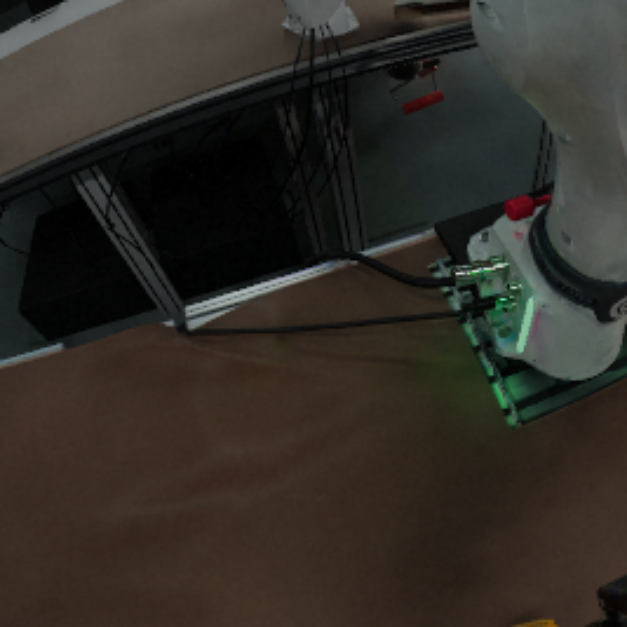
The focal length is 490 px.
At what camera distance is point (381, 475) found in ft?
1.506

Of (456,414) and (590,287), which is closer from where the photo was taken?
(590,287)

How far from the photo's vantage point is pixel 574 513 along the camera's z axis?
1.317 ft

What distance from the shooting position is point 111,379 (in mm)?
567

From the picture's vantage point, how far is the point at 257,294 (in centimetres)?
61.3

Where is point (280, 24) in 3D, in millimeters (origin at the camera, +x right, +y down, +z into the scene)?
(-56, -758, 1125)

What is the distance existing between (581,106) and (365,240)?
4.279ft

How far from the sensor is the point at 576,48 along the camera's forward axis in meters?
0.210

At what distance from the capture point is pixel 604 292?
36.2cm

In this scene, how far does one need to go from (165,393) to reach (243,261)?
0.991 metres

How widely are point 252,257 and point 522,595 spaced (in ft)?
4.161

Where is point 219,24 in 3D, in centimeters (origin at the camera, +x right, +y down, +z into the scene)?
(-23.9, -83.5, 121.2)

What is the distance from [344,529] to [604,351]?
30.7 cm

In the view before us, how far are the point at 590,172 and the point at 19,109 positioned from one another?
1.499m

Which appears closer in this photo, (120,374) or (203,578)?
(203,578)

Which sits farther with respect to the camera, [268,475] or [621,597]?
[268,475]

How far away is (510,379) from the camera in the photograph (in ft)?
1.622

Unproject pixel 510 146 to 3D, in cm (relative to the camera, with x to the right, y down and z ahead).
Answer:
(81.7, -63.8, 177.6)

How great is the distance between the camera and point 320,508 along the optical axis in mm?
449

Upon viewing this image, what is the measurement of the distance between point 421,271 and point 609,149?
33.7cm

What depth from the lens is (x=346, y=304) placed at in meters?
0.580

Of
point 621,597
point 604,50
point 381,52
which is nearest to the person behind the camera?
point 621,597

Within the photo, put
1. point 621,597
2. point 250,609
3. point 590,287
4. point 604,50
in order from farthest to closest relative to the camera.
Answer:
point 250,609, point 590,287, point 604,50, point 621,597
